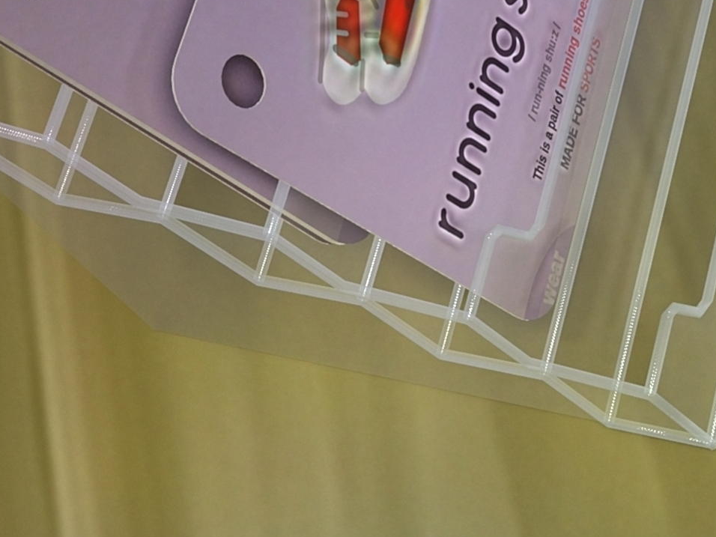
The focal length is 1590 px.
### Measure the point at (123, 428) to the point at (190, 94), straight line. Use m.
0.096 metres.

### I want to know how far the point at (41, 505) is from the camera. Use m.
0.289 metres.

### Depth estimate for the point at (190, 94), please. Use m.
0.213 metres.

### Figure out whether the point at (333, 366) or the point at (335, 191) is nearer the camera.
The point at (335, 191).

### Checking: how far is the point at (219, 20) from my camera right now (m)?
0.217 metres.

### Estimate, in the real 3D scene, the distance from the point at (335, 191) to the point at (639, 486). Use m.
0.077 metres.

